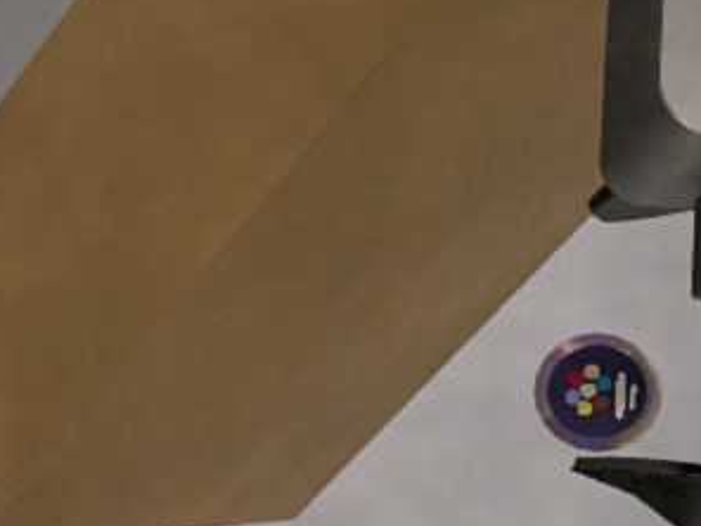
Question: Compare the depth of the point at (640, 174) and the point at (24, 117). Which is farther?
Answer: point at (24, 117)

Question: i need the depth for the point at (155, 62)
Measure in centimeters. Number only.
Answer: 19.2

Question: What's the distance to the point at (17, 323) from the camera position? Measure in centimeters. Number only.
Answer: 18.8

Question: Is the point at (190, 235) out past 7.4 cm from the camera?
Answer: yes

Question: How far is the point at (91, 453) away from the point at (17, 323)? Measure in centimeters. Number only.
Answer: 3.8

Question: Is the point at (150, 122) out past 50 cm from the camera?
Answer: no

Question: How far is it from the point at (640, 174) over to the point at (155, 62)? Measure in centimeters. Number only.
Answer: 12.9

